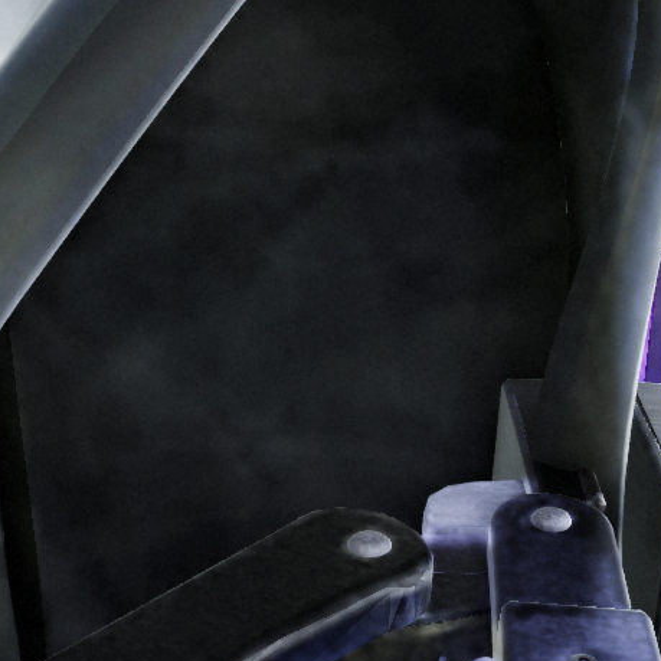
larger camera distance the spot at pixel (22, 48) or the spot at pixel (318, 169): The spot at pixel (318, 169)
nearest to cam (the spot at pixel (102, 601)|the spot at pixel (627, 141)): The spot at pixel (627, 141)
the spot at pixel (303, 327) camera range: 156 millimeters
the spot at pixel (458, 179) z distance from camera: 161 millimeters
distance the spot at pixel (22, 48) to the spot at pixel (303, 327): 73 millimeters
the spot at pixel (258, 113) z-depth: 150 millimeters
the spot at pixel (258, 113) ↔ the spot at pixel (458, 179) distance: 29 millimeters
